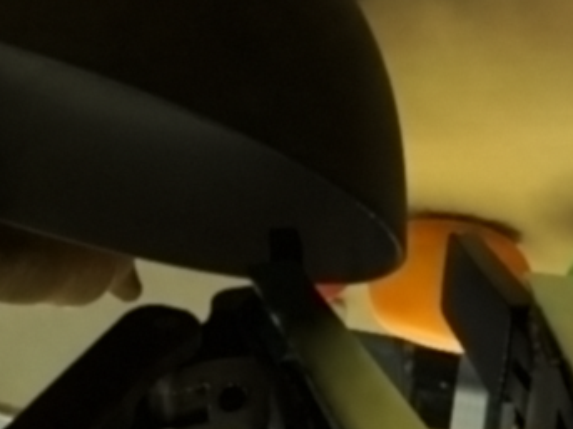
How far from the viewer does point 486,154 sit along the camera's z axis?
25.9cm

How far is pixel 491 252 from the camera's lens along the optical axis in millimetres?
158

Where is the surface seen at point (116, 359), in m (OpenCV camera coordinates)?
(-0.026, 0.021, 0.106)

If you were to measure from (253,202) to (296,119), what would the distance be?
0.129 m

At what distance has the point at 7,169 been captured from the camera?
0.776 feet

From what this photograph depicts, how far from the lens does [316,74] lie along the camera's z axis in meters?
0.112

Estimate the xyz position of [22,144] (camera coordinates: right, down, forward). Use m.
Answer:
(-0.093, -0.025, 0.237)

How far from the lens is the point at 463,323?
0.160 m

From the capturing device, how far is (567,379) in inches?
4.04

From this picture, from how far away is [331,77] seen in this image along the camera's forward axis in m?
0.116

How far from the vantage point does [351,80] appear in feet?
0.397

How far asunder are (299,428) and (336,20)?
0.227 ft

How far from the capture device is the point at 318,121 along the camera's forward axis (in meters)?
0.110

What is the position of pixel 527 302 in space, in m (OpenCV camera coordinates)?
(0.045, 0.016, 0.137)
